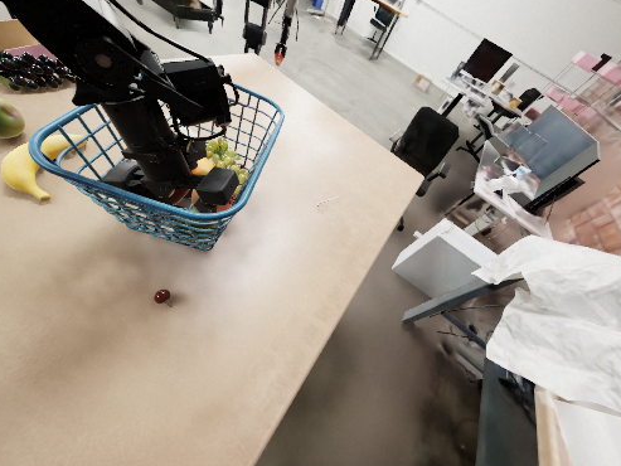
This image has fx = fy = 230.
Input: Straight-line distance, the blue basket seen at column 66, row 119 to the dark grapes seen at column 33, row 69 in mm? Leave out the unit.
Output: 403
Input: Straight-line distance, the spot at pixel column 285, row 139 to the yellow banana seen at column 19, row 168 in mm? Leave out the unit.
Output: 564
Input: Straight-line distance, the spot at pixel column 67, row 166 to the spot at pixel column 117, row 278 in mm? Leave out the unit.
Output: 262
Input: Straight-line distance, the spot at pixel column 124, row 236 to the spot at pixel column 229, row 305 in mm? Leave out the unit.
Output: 219
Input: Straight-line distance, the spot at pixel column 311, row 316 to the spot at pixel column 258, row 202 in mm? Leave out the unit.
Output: 285
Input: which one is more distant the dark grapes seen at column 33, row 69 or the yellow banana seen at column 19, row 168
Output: dark grapes
